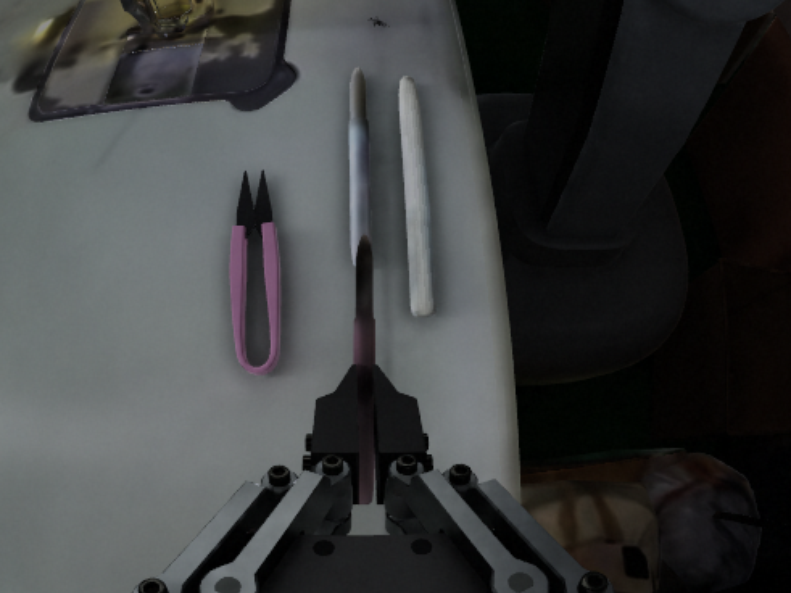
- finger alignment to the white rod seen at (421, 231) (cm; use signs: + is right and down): [3, -4]
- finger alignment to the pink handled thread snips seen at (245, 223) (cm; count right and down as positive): [-6, -4]
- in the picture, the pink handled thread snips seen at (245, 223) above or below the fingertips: above
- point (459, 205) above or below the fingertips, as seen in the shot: above
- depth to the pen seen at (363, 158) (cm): 25
